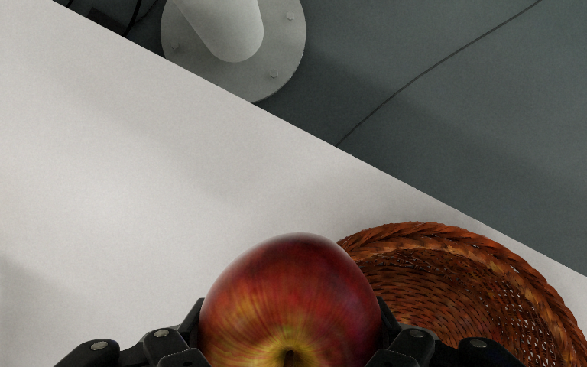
Depth reading at the spot at pixel 582,280?
[A] 55.0 cm
[B] 29.5 cm
B
Tell which is farther away: the spot at pixel 319,324 or the spot at pixel 530,345.
[A] the spot at pixel 319,324
[B] the spot at pixel 530,345
B
depth of the spot at pixel 12,92
[A] 29.6 cm
[B] 62.9 cm
A
Range to the spot at pixel 259,232?
[A] 29.7 cm
[B] 42.2 cm
A
How far is the spot at pixel 238,112 from me, looking through this camera?
[A] 29.4 cm
[B] 50.7 cm
A
what is distance between the spot at pixel 530,345 and the spot at pixel 319,324
[A] 11.2 cm
[B] 23.2 cm
B
Would you say the spot at pixel 174,319 lies more than 70 cm from where the camera is?
[A] Yes
[B] No
B
